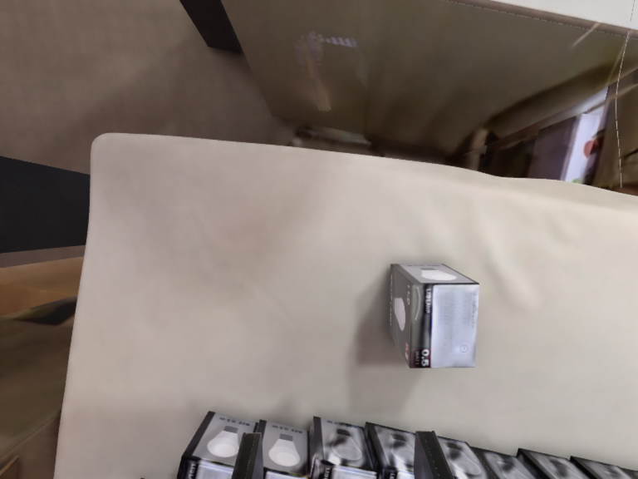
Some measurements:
The distance of the small box at pixel column 447, row 326 from point column 238, row 11 is about 0.626 m.
Measured from the camera, point column 18, row 208 is 0.449 m away.
As the crow flies, point column 379, row 126 to point column 18, row 208 is 0.894 m.
The camera sees the small box at pixel column 447, row 326 at a depth of 0.207 m.
From the viewpoint of this photo, point column 379, row 126 is 1.090 m away.
The distance between the camera and point column 390, row 108 comes out to 0.913 m.
Taking point column 623, row 28 as the reference, point column 365, row 95 is farther away by 0.389 m.
Along the camera's viewing axis, point column 520, row 167 is 0.943 m out.
